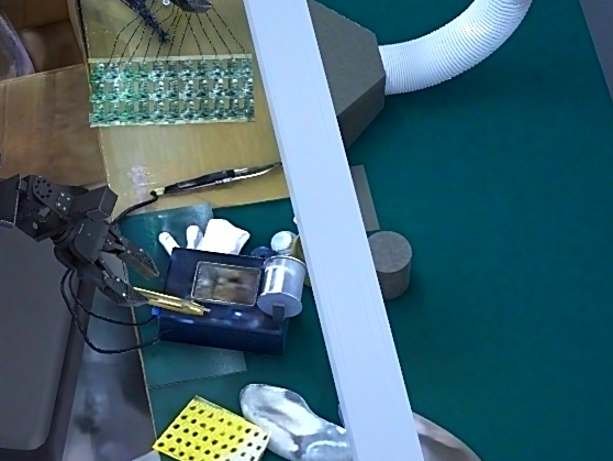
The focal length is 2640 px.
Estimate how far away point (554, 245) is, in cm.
428.1
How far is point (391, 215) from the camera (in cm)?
430.0
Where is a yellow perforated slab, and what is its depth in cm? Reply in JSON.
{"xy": [225, 449], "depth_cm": 402.1}
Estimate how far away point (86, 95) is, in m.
4.998
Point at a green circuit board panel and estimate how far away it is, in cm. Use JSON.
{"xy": [221, 74], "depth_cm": 444.1}
